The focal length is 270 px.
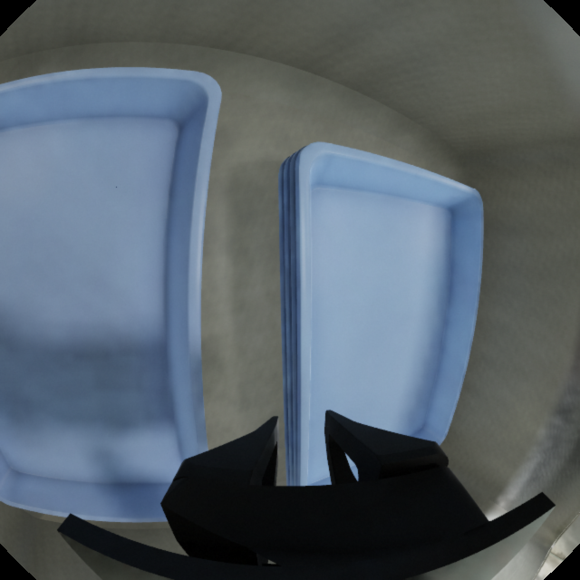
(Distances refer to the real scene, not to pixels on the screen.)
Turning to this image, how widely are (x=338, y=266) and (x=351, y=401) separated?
0.112m

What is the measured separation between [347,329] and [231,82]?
0.643 ft

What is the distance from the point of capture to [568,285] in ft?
0.485

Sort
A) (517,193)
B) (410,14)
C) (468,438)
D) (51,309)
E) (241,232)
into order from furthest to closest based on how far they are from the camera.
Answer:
(468,438), (517,193), (241,232), (51,309), (410,14)

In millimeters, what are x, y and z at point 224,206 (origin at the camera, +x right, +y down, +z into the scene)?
(-43, -54, 163)

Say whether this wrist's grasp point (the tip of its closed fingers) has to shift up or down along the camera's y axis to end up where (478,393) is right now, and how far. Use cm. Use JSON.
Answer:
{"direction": "down", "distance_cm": 4.9}

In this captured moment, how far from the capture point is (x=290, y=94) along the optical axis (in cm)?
16.0

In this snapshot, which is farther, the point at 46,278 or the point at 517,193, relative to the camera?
the point at 517,193

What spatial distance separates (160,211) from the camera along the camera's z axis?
131mm

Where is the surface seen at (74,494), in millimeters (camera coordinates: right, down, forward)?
(-166, 157, 111)

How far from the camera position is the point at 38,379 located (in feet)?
0.355

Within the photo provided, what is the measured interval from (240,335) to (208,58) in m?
0.196

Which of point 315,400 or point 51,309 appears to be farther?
point 315,400

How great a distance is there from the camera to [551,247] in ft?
0.536

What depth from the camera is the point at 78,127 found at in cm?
9.8

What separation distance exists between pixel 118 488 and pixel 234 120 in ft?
0.941

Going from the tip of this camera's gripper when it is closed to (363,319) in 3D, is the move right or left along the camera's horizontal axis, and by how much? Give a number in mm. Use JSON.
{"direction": "right", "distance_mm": 49}

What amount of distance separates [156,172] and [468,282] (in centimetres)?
27.3

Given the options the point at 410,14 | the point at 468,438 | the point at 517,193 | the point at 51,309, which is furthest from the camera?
the point at 468,438

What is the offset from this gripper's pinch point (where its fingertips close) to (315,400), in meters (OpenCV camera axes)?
(0.013, 0.013, 0.061)

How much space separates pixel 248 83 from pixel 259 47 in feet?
0.097

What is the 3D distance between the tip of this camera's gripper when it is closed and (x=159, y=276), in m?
0.111

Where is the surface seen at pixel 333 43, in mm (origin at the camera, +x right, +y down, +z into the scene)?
(27, -153, 112)

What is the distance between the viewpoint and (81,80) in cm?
7.3

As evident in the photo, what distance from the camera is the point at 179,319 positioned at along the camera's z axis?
0.127 m

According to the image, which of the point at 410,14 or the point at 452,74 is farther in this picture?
the point at 452,74

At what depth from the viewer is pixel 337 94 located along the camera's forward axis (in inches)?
6.52
